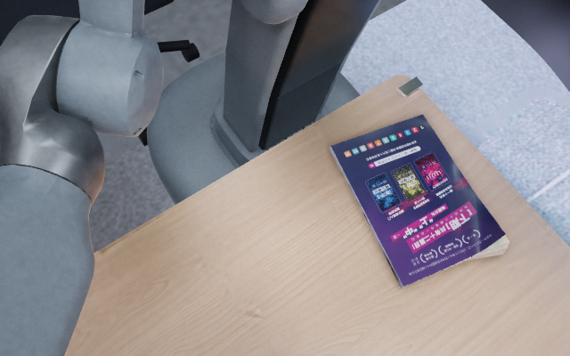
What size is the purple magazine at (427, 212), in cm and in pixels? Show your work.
Real size ≈ 26.0 cm
Edge pixels: (384, 127), (455, 265)
Size in pixels = √((455 - 384)² + (265 - 127)²) = 155 px
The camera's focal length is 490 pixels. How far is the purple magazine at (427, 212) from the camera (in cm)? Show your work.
Distance = focal length × real size / size in pixels = 490 × 26.0 / 155 = 82.2 cm
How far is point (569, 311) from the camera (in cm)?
75.4
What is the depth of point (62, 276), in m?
0.325
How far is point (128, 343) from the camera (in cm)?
69.2
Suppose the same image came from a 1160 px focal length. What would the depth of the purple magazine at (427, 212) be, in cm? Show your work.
Distance = focal length × real size / size in pixels = 1160 × 26.0 / 155 = 194.6 cm
